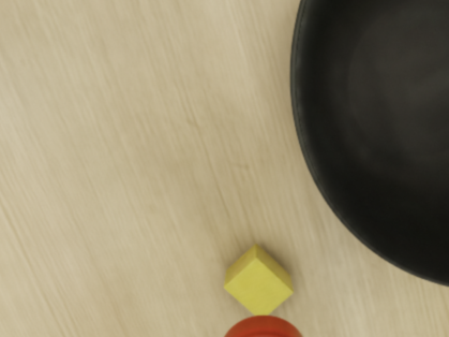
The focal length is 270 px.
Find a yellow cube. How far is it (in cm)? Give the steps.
Location: (262, 270)
Edges: (240, 301), (278, 263)
Span in pixels = √((278 - 240)² + (301 - 263)²) = 54 px
Real span ≈ 3.2 cm
Distance = focal length · real span / span in pixels = 270 · 3.2 / 54 = 16.0 cm
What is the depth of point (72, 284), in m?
0.181
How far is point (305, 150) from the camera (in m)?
0.098
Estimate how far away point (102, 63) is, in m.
0.158
